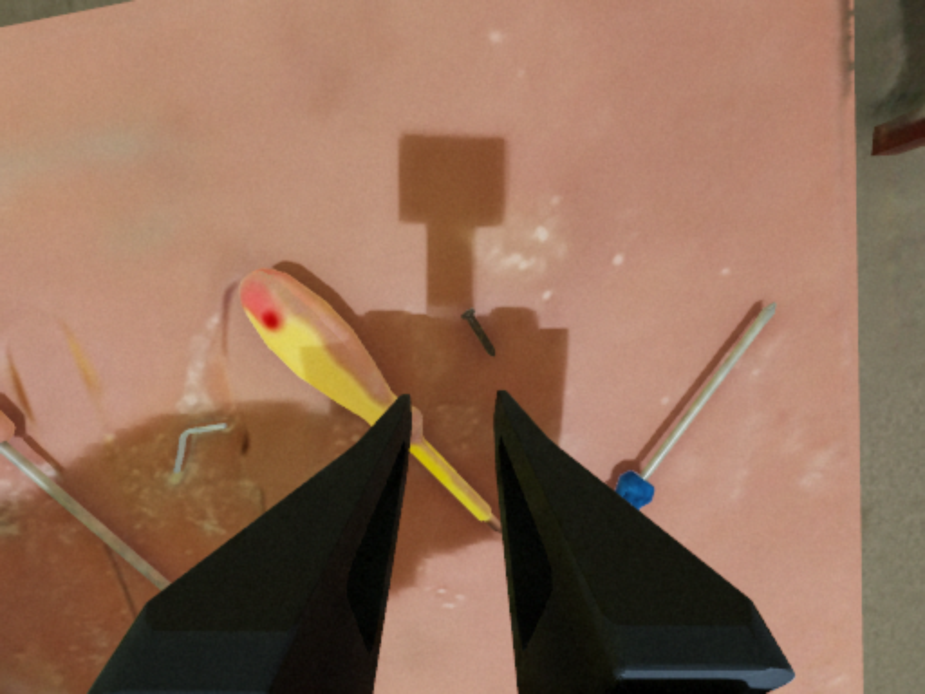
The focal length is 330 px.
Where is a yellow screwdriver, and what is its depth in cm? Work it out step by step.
Location: (324, 355)
Edges: (290, 368), (341, 318)
Apparent size = sqrt((341 - 290)^2 + (368 - 318)^2) = 71 px
Real size: about 2.7 cm
Depth = focal length * real size / apparent size = 330 * 2.7 / 71 = 12.5 cm
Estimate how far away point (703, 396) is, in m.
0.148
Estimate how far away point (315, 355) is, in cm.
12.3
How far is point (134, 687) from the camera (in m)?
0.033
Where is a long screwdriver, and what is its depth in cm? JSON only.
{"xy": [107, 537], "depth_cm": 15.3}
